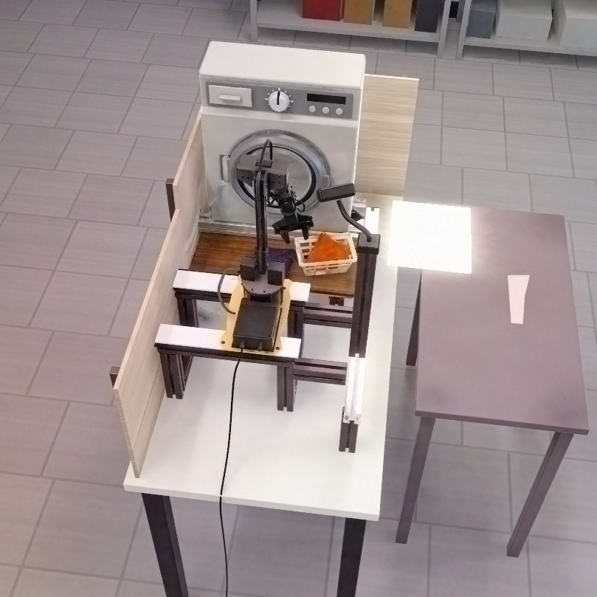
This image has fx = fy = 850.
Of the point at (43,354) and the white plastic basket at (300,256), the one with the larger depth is the point at (43,354).
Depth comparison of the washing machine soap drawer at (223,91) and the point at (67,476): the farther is the point at (67,476).
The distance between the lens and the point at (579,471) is 9.2 feet.
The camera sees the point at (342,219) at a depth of 7.3 feet.
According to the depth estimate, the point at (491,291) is 7.7 feet from the camera.
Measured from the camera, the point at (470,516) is 8.8 feet away.
